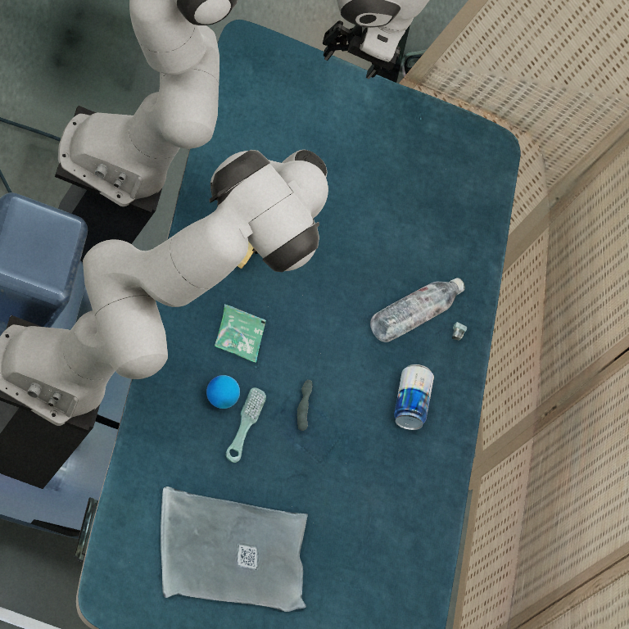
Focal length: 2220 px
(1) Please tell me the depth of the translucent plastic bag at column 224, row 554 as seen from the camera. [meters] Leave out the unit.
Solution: 4.13
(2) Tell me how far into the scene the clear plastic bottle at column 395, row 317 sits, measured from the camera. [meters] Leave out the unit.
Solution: 4.45
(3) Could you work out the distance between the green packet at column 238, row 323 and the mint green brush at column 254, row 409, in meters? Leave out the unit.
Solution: 0.19
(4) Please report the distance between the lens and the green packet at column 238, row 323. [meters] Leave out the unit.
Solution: 4.37
